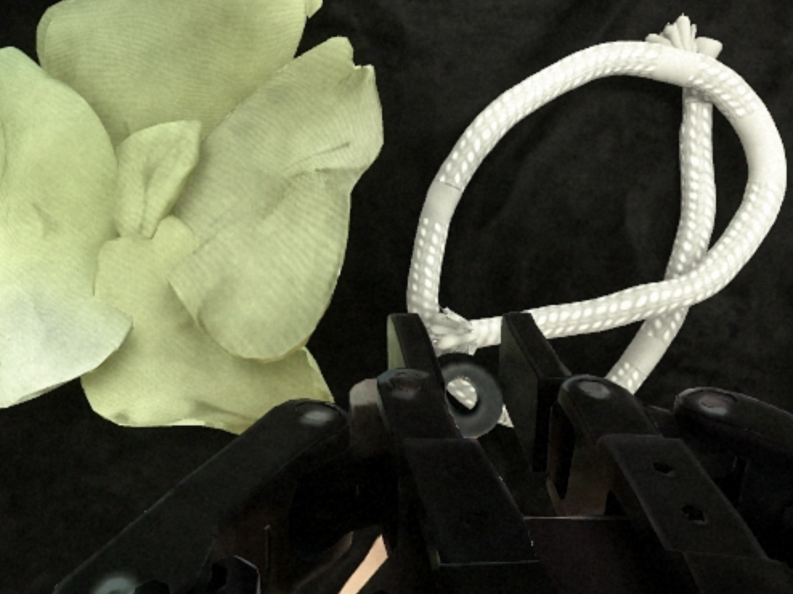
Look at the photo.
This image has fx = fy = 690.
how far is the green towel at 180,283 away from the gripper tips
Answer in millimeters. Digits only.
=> 109
